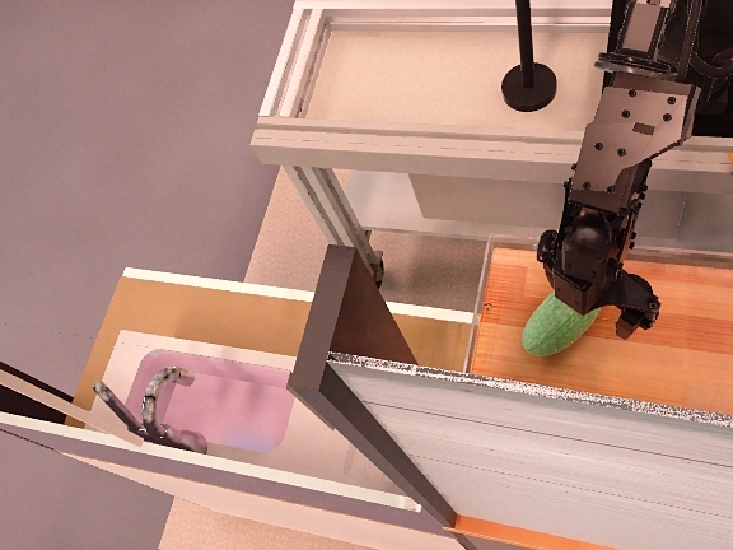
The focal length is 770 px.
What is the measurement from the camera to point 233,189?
1.48 metres

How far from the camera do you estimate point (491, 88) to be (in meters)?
0.87

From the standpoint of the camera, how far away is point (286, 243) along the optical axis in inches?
55.09

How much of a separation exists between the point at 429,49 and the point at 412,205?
286mm

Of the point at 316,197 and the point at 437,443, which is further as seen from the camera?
the point at 316,197

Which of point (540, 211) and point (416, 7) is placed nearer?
point (416, 7)

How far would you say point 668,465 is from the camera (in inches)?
12.28

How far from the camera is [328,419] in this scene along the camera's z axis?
33.1 cm

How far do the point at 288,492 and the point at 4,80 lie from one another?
1493mm

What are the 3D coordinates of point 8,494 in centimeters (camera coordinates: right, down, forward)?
(-61.4, 37.7, 131.6)

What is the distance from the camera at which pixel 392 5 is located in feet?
2.96

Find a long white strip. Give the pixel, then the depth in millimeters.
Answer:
[154,274], 900 millimeters

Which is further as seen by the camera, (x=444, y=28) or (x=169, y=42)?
(x=169, y=42)

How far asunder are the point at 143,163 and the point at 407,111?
0.85 metres

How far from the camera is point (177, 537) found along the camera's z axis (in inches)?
47.73

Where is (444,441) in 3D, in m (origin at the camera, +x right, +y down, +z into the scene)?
(0.038, 0.081, 0.373)

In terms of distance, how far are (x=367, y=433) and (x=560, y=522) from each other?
0.25m

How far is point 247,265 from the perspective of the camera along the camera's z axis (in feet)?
4.59
